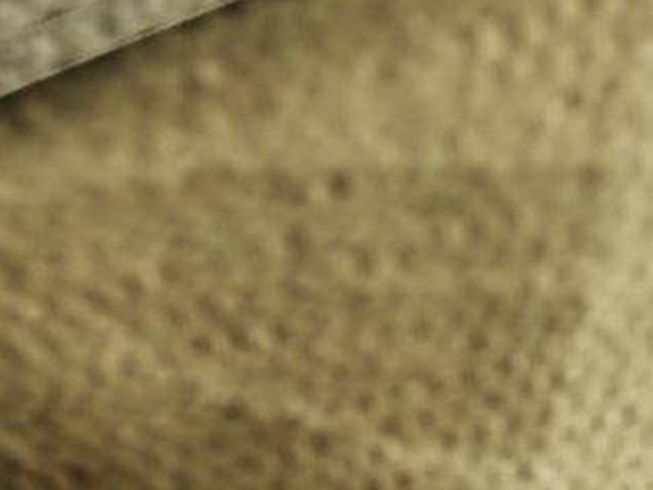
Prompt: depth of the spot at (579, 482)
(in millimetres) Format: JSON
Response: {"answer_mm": 113}

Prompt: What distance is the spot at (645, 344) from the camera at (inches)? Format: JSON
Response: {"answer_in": 4.0}

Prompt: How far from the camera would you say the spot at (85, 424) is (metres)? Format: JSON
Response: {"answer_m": 0.099}

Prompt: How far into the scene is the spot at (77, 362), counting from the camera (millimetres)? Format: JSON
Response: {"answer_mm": 94}

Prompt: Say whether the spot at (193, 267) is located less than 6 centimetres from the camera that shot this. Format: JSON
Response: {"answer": false}

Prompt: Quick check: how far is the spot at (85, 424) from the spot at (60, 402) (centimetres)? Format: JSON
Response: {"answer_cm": 0.3}

